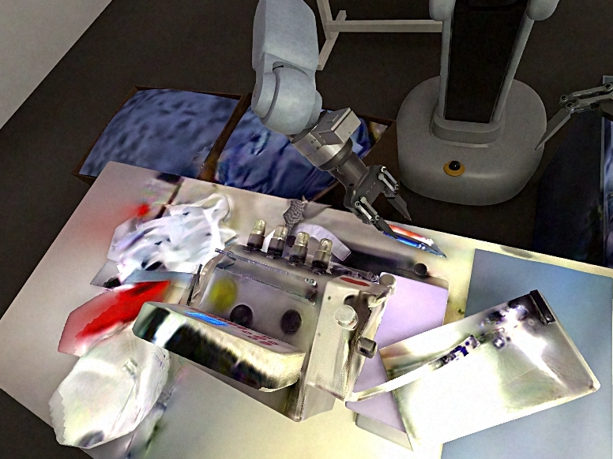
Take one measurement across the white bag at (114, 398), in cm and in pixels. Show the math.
Actual size ≈ 16.3 cm
Edge pixels: (77, 360), (139, 423)
Size in the image = √((139 - 77)² + (423 - 360)²) = 88 px
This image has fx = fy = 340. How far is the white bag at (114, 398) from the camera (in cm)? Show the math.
Distance from the camera = focal length · actual size / size in the image = 340 · 16.3 / 88 = 63.0 cm
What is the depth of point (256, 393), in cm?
39.3
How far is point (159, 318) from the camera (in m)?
0.353
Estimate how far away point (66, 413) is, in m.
0.567
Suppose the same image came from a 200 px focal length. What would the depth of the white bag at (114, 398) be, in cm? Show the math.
Distance from the camera = focal length · actual size / size in the image = 200 · 16.3 / 88 = 37.0 cm
